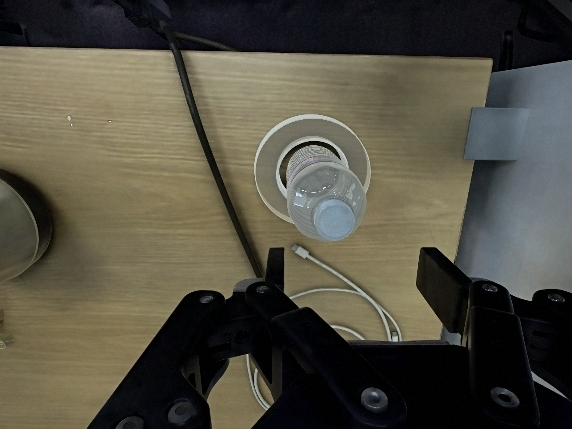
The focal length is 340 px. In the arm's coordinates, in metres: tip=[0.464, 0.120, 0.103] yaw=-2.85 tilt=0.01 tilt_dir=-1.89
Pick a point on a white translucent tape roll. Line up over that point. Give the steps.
White translucent tape roll: pixel (318, 124)
Spot straight below the gripper: (332, 221)
Gap right in the image: about 0.006 m, ignoring height (the point only appears left of the landing spot because of the viewpoint)
Gap up in the image: about 0.054 m
Image right, in the arm's axes = (cos(yaw), sin(yaw)) = (cos(-2.85), sin(-2.85)) = (-0.958, -0.287)
Image up, in the arm's axes = (-sin(yaw), cos(yaw)) = (0.287, -0.958)
Move = gap right * image right + gap up * image up = 0.006 * (-0.958, -0.287) + 0.054 * (0.287, -0.958) = (0.010, -0.053) m
New position = tip + move = (0.464, 0.120) + (0.010, -0.053) = (0.474, 0.067) m
Distance to move = sqrt(0.010^2 + (-0.053)^2) = 0.054 m
Lined up before moving (within 0.02 m)? 0.054 >= 0.02, so no
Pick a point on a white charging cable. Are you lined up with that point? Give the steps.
White charging cable: pixel (304, 253)
Spot straight below the gripper: (332, 221)
Gap right in the image: about -0.006 m
Gap up in the image: about -0.107 m
Image right, in the arm's axes = (cos(yaw), sin(yaw)) = (cos(-2.85), sin(-2.85)) = (-0.958, -0.287)
Image up, in the arm's axes = (-sin(yaw), cos(yaw)) = (0.287, -0.958)
Move = gap right * image right + gap up * image up = -0.006 * (-0.958, -0.287) + (-0.107) * (0.287, -0.958) = (-0.025, 0.104) m
New position = tip + move = (0.464, 0.120) + (-0.025, 0.104) = (0.439, 0.224) m
Distance to move = sqrt((-0.025)^2 + 0.104^2) = 0.107 m
Lined up (within 0.02 m)? 0.107 >= 0.02, so no
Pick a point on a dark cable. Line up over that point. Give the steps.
Dark cable: pixel (182, 70)
Spot straight below the gripper: (332, 221)
Gap right in the image: about -0.138 m
Gap up in the image: about 0.109 m
Image right, in the arm's axes = (cos(yaw), sin(yaw)) = (cos(-2.85), sin(-2.85)) = (-0.958, -0.287)
Image up, in the arm's axes = (-sin(yaw), cos(yaw)) = (0.287, -0.958)
Move = gap right * image right + gap up * image up = -0.138 * (-0.958, -0.287) + 0.109 * (0.287, -0.958) = (0.163, -0.065) m
New position = tip + move = (0.464, 0.120) + (0.163, -0.065) = (0.627, 0.055) m
Distance to move = sqrt(0.163^2 + (-0.065)^2) = 0.175 m
Lined up before moving (within 0.02 m)? 0.175 >= 0.02, so no
